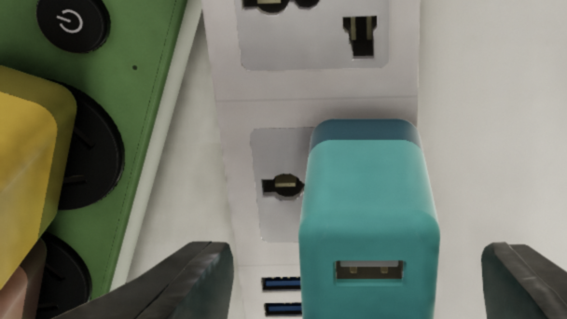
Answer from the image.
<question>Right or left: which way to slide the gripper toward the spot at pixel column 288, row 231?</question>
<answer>left</answer>
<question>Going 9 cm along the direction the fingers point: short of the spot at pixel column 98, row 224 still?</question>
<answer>no</answer>
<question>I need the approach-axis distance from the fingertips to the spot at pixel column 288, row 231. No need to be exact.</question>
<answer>roughly 4 cm</answer>
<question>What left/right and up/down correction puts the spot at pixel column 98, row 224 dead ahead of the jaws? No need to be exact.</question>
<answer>7 cm left, 1 cm up</answer>
